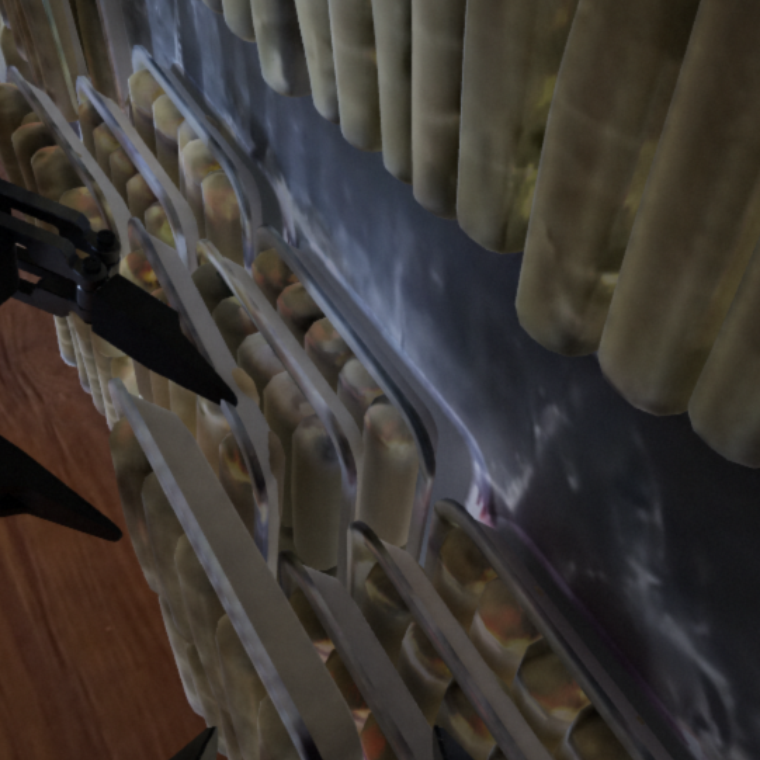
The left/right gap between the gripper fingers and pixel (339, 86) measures 3 mm right.
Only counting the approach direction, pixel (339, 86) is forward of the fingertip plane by 48 mm.
